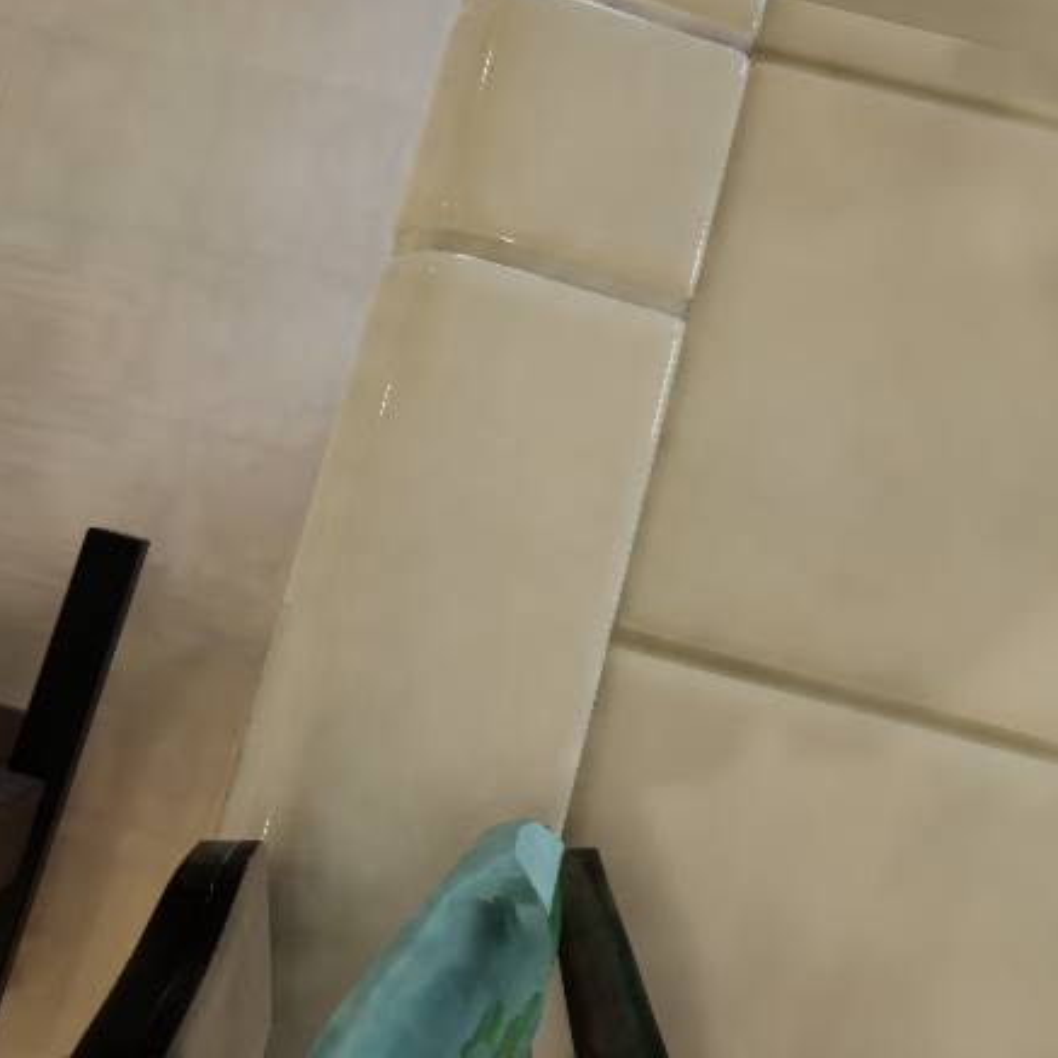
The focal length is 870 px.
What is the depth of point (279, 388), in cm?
103.9
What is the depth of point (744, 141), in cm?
11.3
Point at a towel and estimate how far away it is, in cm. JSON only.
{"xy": [480, 998], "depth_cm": 6.6}
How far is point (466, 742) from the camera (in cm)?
10.1
